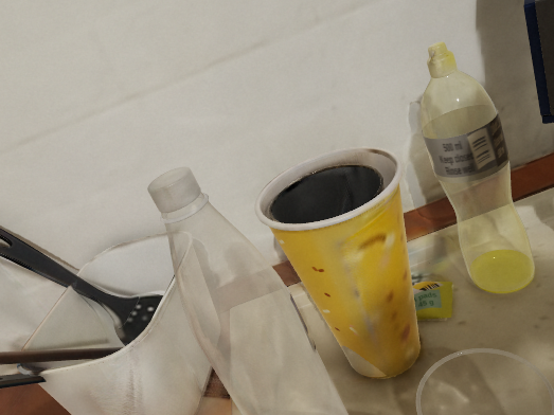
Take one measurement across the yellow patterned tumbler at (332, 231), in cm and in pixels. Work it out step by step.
True size ≈ 16.3 cm
Edges: (325, 152), (343, 346)
Apparent size = √((343 − 325)² + (346 − 152)²) = 195 px
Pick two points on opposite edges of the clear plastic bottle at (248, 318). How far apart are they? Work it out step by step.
True size ≈ 6.7 cm
Edges: (198, 344), (292, 297)
Apparent size = √((292 − 198)² + (344 − 297)²) = 105 px
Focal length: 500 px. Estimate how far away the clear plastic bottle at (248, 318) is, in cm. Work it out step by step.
Depth = focal length × true size ÷ apparent size = 500 × 6.7 ÷ 105 = 31.9 cm
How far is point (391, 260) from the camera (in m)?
0.37
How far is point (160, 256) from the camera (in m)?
0.55
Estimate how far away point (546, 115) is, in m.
0.33
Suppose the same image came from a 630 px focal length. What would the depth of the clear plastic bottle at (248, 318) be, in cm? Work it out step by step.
Depth = focal length × true size ÷ apparent size = 630 × 6.7 ÷ 105 = 40.2 cm
